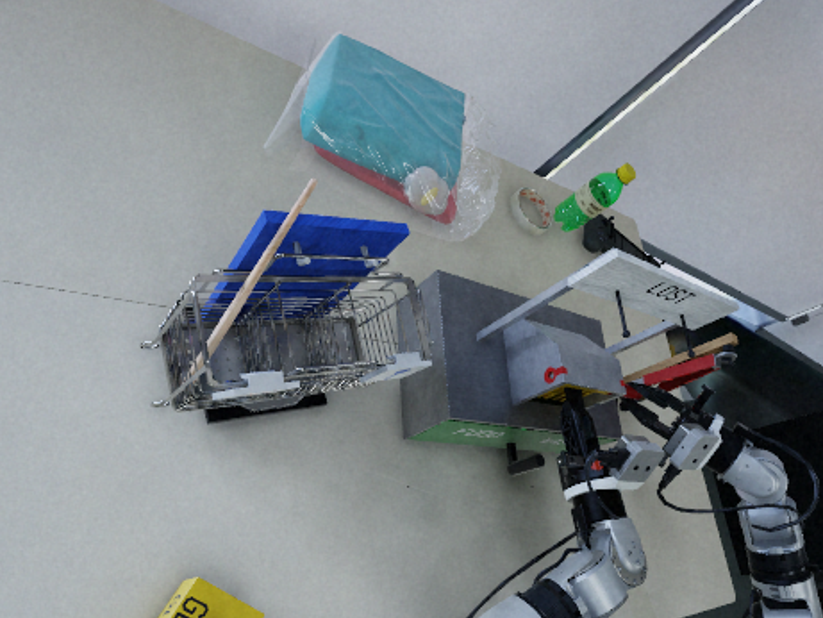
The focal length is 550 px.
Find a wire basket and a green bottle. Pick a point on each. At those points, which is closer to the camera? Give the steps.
Wire basket: at (306, 349), depth ≈ 58.0 cm
Green bottle: at (609, 183), depth ≈ 94.5 cm
Depths: 58.0 < 94.5
Closer: wire basket
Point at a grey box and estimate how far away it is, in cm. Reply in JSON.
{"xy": [472, 367], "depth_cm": 64.1}
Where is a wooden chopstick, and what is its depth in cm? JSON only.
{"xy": [247, 288], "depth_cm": 42.4}
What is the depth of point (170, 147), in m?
0.609
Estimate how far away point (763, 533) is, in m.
0.639
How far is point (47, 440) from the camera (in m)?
0.454
